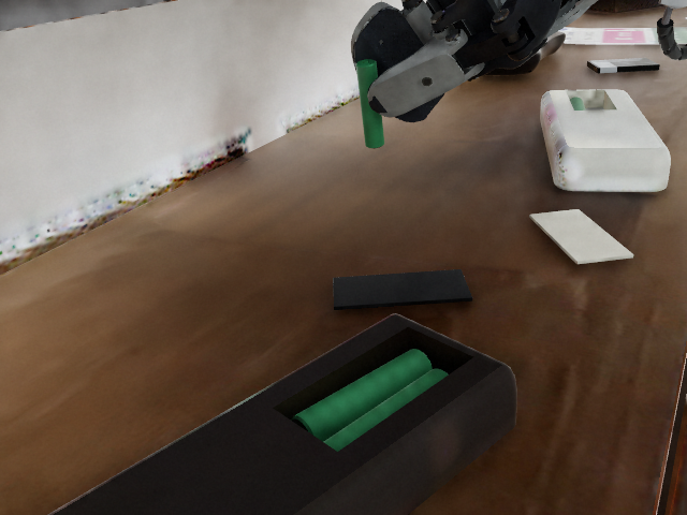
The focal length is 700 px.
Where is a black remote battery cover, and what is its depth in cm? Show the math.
Pixel: (456, 292)
Edge pixels: (332, 293), (466, 285)
Size in pixels = sqrt((466 - 332)^2 + (293 - 285)^2) = 134 px
True size: about 5.0 cm
Distance = focal length * true size / size in pixels = 700 * 5.0 / 134 = 26.1 cm
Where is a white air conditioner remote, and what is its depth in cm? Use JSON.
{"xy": [597, 133], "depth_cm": 36.5}
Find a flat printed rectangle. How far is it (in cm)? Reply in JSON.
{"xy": [622, 35], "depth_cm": 73.6}
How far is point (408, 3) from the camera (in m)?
0.347
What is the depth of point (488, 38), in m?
0.311
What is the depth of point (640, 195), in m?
0.340
